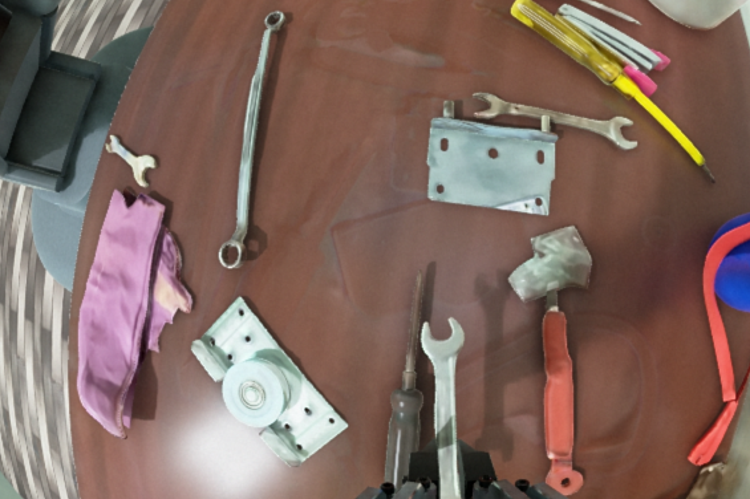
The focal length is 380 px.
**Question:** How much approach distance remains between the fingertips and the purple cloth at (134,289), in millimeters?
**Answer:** 38

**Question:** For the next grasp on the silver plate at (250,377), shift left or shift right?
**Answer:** left

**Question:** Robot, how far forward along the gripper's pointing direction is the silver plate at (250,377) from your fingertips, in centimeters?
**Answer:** 2.8

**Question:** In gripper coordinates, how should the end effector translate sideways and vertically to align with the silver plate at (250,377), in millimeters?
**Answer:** 124 left, 24 up

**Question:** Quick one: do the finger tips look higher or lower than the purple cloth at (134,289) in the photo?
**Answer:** lower

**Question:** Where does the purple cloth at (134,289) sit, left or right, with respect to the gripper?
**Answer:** left

